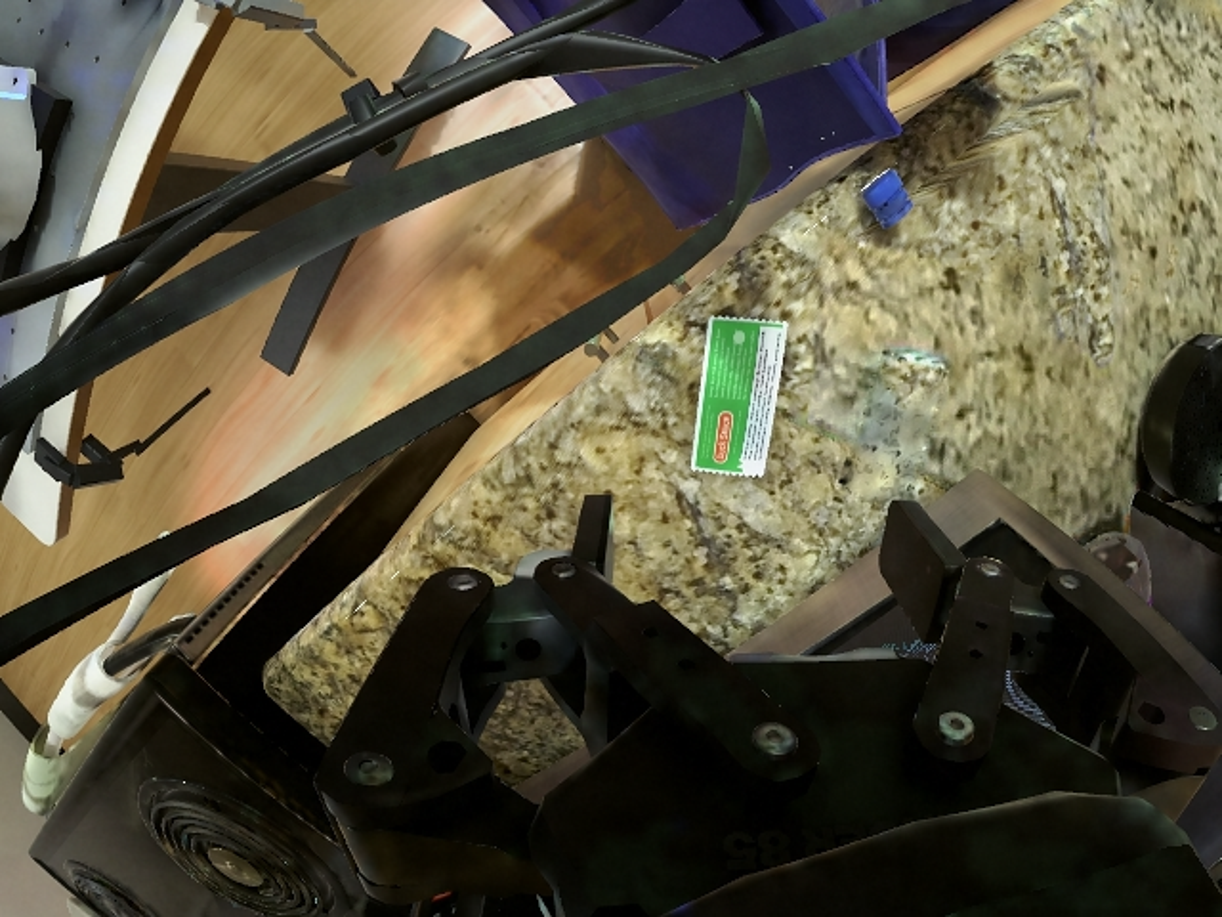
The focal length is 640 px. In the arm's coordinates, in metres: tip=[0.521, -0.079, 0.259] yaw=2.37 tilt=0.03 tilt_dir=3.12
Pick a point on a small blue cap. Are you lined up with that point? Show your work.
Small blue cap: pixel (879, 195)
Spot straight below the gripper: (687, 376)
Offset right in the picture ≈ 0.096 m
Offset up in the picture ≈ 0.105 m
Picture right, in the arm's axes = (cos(yaw), sin(yaw)) = (cos(2.37), sin(2.37)) = (-0.717, 0.697)
Picture up, in the arm's axes = (-sin(yaw), cos(yaw)) = (-0.697, -0.717)
Move = offset right × picture right + offset up × picture up = 0.096 × (-0.717, 0.697) + 0.105 × (-0.697, -0.717) = (-0.142, -0.008) m
New position = tip + move = (0.521, -0.079) + (-0.142, -0.008) = (0.379, -0.087) m
Distance to move = √((-0.142)² + (-0.008)²) = 0.142 m
Lined up (within 0.02 m)? 0.142 ≥ 0.02, so no
